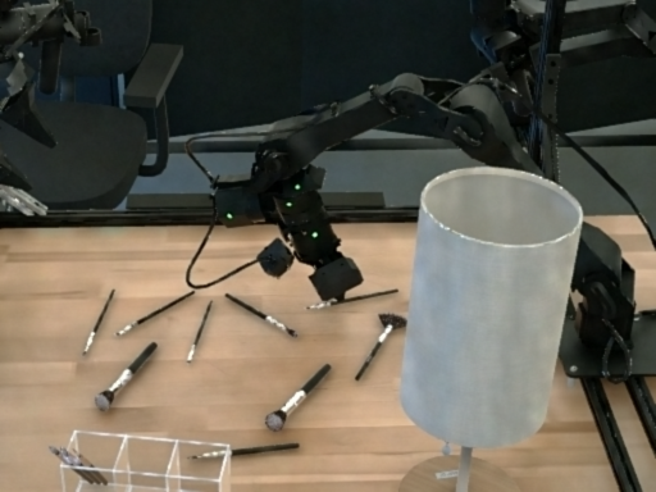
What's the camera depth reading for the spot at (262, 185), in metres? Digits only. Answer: 1.63
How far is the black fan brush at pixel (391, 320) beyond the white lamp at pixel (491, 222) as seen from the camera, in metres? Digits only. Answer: 0.42
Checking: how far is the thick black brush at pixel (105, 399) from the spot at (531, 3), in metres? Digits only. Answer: 0.99
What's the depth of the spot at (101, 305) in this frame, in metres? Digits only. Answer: 1.79
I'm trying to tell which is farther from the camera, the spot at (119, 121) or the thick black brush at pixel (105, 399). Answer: spot at (119, 121)
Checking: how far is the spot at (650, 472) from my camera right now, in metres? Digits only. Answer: 1.53
